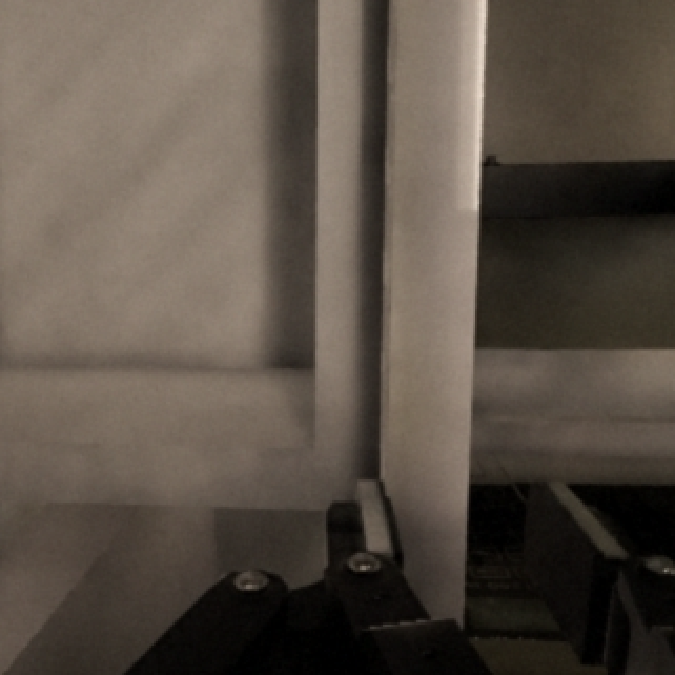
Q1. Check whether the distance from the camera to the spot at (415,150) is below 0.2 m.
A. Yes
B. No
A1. A

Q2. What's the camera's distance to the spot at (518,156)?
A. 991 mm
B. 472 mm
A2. A

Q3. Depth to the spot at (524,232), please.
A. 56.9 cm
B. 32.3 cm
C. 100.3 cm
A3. C

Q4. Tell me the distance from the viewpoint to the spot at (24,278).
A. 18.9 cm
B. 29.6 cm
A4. B

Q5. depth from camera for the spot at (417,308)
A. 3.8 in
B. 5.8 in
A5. B

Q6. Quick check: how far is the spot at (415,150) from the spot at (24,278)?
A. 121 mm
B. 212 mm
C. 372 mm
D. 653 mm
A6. B

